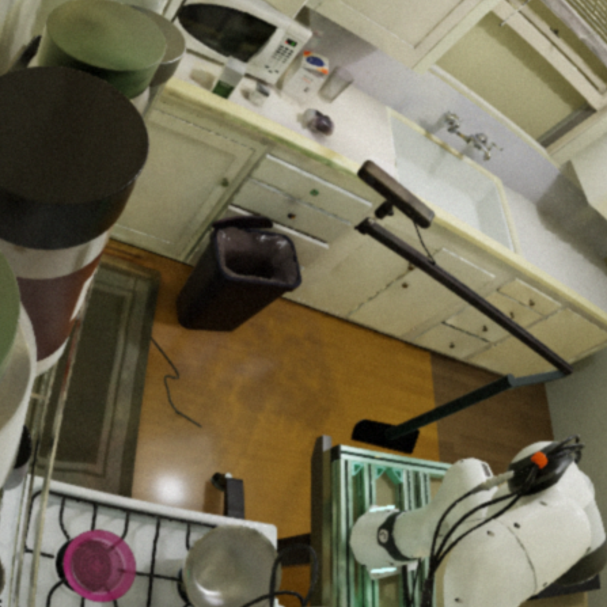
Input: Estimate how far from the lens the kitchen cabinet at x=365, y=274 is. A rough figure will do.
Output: About 2.3 meters.
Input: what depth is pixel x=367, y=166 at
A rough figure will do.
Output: About 1.0 meters.
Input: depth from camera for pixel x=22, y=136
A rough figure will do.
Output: About 0.1 meters.
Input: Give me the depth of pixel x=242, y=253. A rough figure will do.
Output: About 2.0 meters.
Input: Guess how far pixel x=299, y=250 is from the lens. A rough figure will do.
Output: About 2.2 meters.
